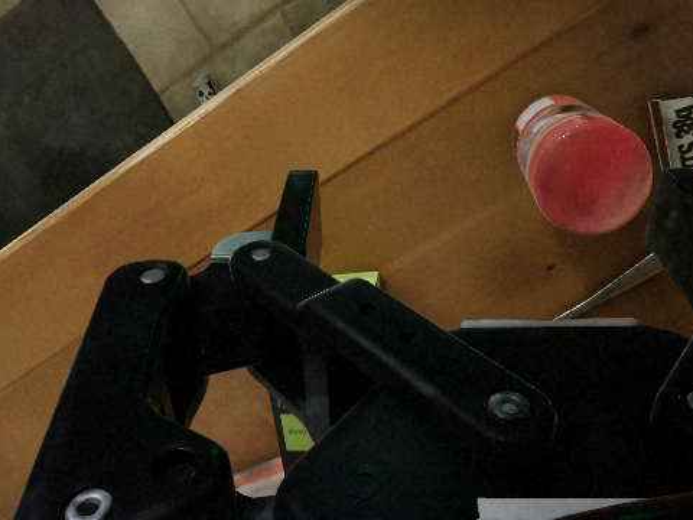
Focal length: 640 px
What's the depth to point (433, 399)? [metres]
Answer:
approx. 0.082 m
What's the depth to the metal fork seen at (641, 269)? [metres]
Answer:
approx. 0.415 m
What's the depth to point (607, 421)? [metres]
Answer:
approx. 0.085 m
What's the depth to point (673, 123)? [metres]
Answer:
approx. 0.359 m
